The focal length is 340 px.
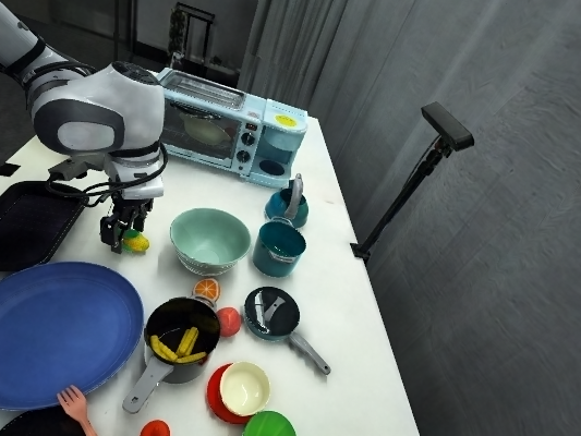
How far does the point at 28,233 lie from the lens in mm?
646

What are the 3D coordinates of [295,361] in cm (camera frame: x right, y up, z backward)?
(0.9, -26.9, -63.3)

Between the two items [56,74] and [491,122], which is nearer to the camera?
[56,74]

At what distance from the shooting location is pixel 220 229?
76.7cm

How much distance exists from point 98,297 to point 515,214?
0.897m

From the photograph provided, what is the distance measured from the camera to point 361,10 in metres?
1.677

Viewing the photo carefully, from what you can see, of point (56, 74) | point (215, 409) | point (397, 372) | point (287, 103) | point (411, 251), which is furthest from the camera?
point (287, 103)

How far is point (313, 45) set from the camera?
1970 millimetres

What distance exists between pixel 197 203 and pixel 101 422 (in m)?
0.532

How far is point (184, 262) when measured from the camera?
65.8 centimetres

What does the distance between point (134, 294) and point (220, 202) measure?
38.3 centimetres

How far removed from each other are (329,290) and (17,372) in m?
0.588

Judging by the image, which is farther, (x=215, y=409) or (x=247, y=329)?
(x=247, y=329)

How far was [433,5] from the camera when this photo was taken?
1.253 meters

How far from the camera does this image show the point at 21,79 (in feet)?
1.513

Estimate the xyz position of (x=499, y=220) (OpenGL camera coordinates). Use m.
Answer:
(0.500, -0.007, -0.828)

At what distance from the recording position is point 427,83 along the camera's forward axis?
4.058 ft
